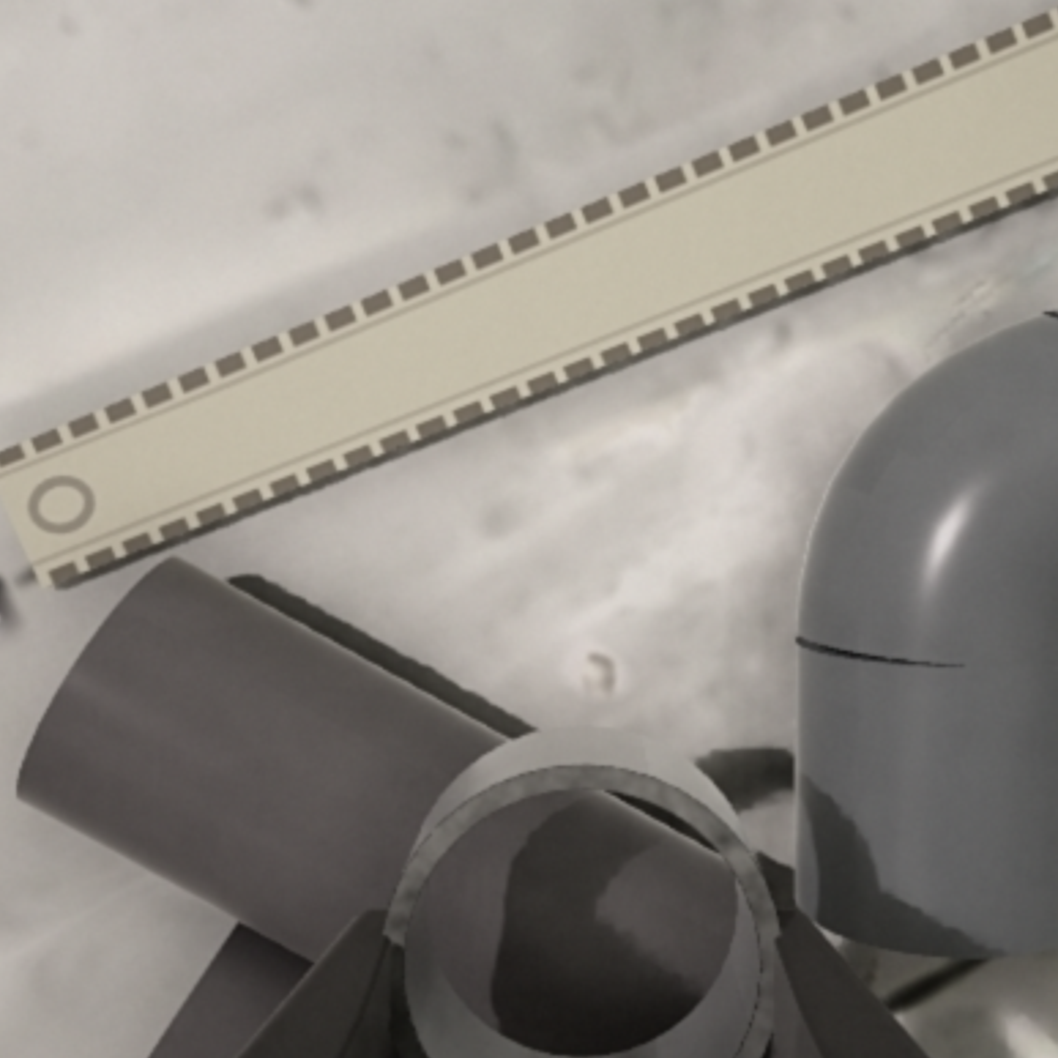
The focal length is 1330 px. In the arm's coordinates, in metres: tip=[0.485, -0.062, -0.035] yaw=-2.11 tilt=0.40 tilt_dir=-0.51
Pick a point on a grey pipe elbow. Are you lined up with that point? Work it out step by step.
Grey pipe elbow: pixel (1053, 512)
Where the gripper would land: (583, 871)
Offset right in the picture ≈ 0.044 m
Offset up in the picture ≈ 0.036 m
Picture right, in the arm's axes = (cos(yaw), sin(yaw)) = (cos(-2.11), sin(-2.11)) = (-0.513, -0.858)
Picture up, in the arm's axes = (-sin(yaw), cos(yaw)) = (0.858, -0.513)
Move = offset right × picture right + offset up × picture up = 0.044 × (-0.513, -0.858) + 0.036 × (0.858, -0.513) = (0.008, -0.056) m
New position = tip + move = (0.485, -0.062) + (0.008, -0.056) = (0.493, -0.118) m
Length of the move = √(0.008² + (-0.056)²) = 0.057 m
Lined up (within 0.02 m)? 0.057 ≥ 0.02, so no
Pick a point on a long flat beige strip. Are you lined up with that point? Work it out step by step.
Long flat beige strip: pixel (930, 140)
Where the gripper would land: (583, 871)
Offset right in the picture ≈ 0.040 m
Offset up in the picture ≈ 0.076 m
Picture right, in the arm's axes = (cos(yaw), sin(yaw)) = (cos(-2.11), sin(-2.11)) = (-0.513, -0.858)
Picture up, in the arm's axes = (-sin(yaw), cos(yaw)) = (0.858, -0.513)
Move = offset right × picture right + offset up × picture up = 0.040 × (-0.513, -0.858) + 0.076 × (0.858, -0.513) = (0.045, -0.073) m
New position = tip + move = (0.485, -0.062) + (0.045, -0.073) = (0.530, -0.135) m
Length of the move = √(0.045² + (-0.073)²) = 0.086 m
Lined up (within 0.02 m)? 0.086 ≥ 0.02, so no
